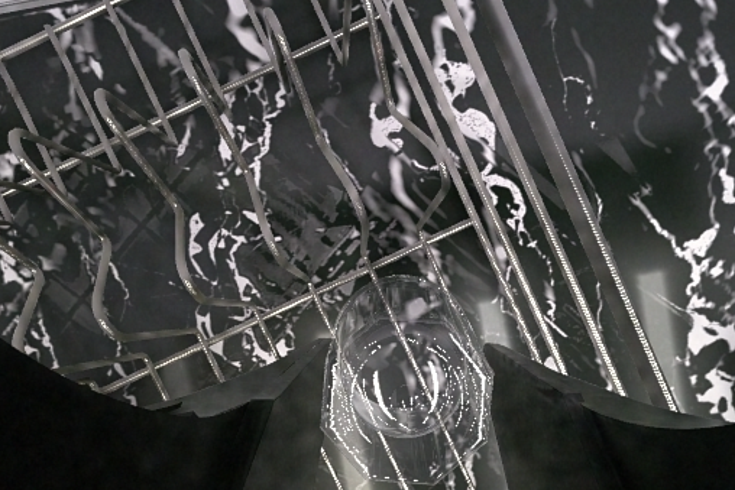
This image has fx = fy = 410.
In this image, the depth of the silver wire dish rack @ (16, 133) is roughly 13.2 centimeters.
The lateral correction needed for the silver wire dish rack @ (16, 133) is to the left.
